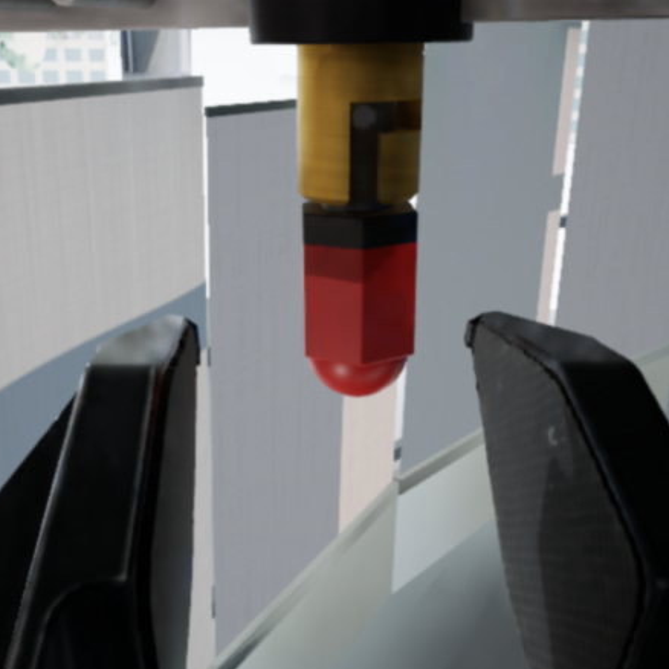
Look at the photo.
* **line length the surface at (623,382) to the surface at (315,263):** 4.5 cm
* **nearest to cam (the surface at (633,504)|the surface at (315,263)):** the surface at (633,504)
* **range to the surface at (385,103):** 10.8 cm
* **excess range of the surface at (345,306) relative to the surface at (623,382):** 3.4 cm
* **the surface at (550,443) to the surface at (633,504) straight line:** 1.5 cm
* **the surface at (517,474) depth (from camera):** 9.0 cm
